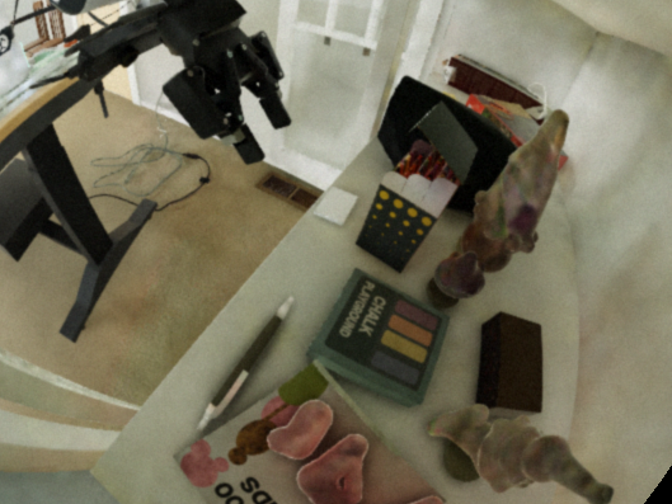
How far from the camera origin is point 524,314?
0.303 meters

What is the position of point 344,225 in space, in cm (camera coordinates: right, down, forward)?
(1.0, -2.9, 32.3)

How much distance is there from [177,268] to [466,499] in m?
1.062

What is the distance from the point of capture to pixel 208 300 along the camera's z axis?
0.935 meters

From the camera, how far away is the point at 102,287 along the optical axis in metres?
0.770

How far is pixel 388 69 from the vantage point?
1.105 ft

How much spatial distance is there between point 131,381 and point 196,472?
807 mm

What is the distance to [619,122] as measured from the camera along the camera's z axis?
327mm

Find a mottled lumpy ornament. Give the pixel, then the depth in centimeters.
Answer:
[493, 447], 15.4 centimeters

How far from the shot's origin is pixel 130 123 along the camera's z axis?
4.555 feet

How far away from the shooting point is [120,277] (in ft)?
2.911

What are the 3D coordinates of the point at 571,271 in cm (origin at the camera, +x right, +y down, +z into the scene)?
(37.2, 3.7, 36.8)

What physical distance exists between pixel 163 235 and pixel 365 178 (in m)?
0.972

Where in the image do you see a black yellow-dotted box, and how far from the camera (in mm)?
(385, 235), 276 mm

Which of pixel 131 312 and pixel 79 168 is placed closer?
pixel 131 312

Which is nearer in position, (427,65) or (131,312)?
(427,65)

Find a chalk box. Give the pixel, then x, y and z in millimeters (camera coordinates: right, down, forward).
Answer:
[385,337], at (40, 69, 231)

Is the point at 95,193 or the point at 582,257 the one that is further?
the point at 95,193

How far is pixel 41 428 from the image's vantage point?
0.310ft

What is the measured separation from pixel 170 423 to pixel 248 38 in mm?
345

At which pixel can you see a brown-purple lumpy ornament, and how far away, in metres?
(526, 168), 0.231 metres
